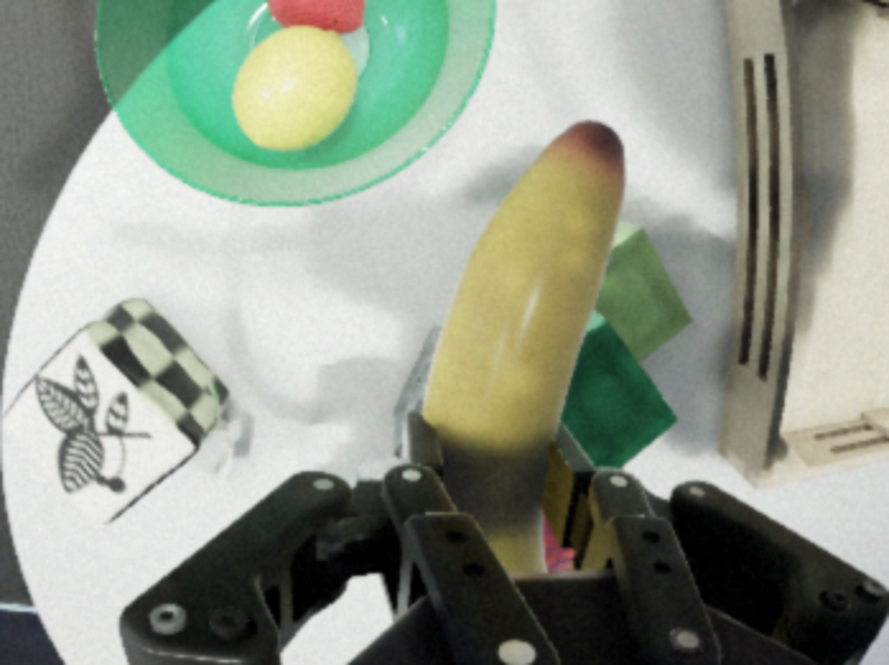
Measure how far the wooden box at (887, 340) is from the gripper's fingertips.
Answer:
35.1 centimeters
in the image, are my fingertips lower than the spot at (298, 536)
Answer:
no
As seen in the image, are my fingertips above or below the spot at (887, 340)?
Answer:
below
